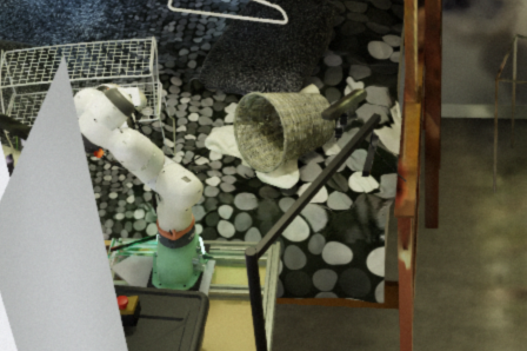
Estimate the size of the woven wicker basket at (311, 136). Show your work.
Physical size ≈ 35.5 cm
Opposite edges: (234, 132), (333, 132)
Apparent size = 333 - 234 = 99 px
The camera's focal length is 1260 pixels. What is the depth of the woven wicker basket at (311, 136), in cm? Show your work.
Distance from the camera = focal length * physical size / apparent size = 1260 * 35.5 / 99 = 451.8 cm
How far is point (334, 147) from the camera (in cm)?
450.9
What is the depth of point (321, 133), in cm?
446.0
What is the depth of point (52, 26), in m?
5.341
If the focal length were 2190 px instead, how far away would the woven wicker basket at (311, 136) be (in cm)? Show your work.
Distance from the camera = focal length * physical size / apparent size = 2190 * 35.5 / 99 = 785.3 cm
